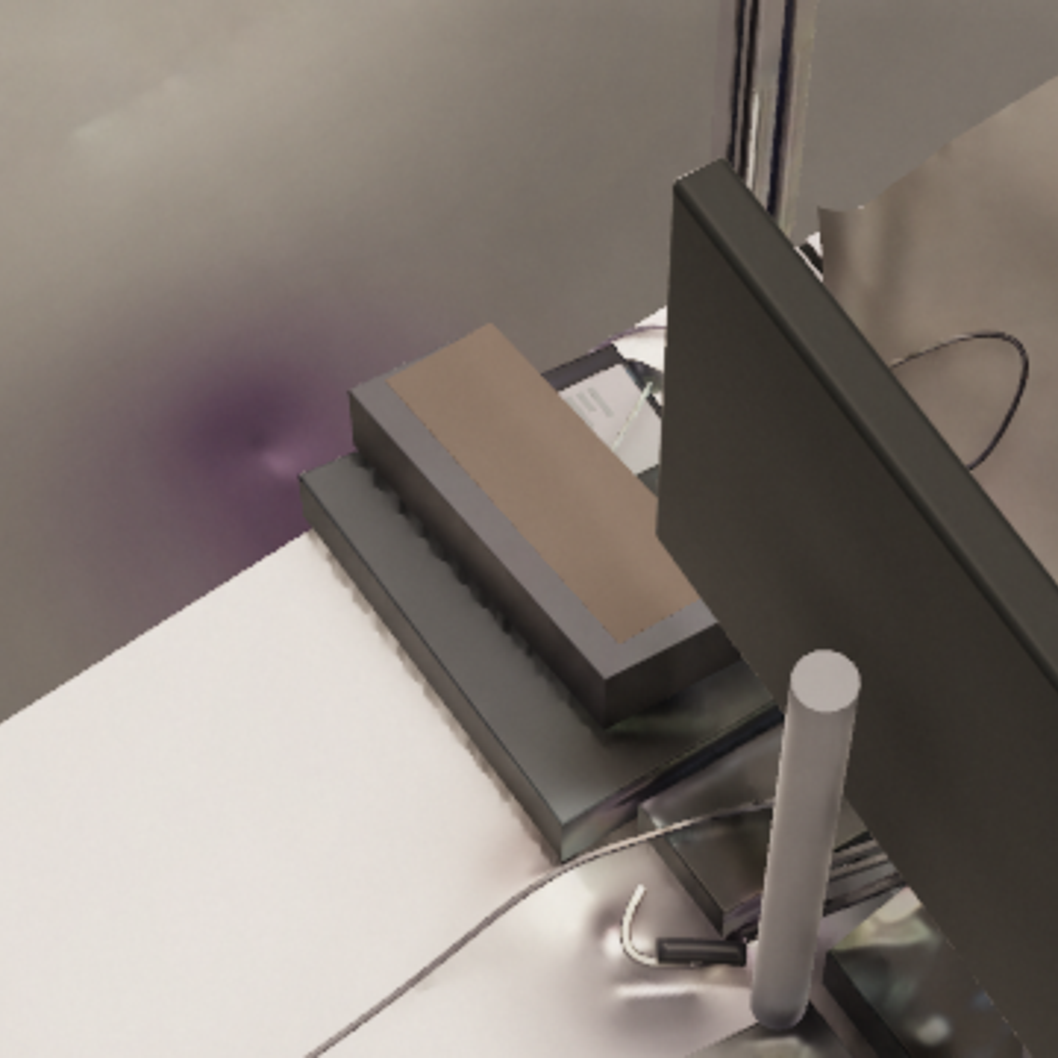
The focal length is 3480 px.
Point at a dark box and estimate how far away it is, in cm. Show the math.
Location: (456, 412)
Opposite edges: (408, 361), (691, 684)
Size in the image = sqrt((691 - 408)**2 + (684 - 361)**2) = 429 px
True size ~ 25.4 cm
Depth = focal length * true size / size in the image = 3480 * 25.4 / 429 = 206.0 cm
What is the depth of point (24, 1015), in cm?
197.1
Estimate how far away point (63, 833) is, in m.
2.026
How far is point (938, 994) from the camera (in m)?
1.929
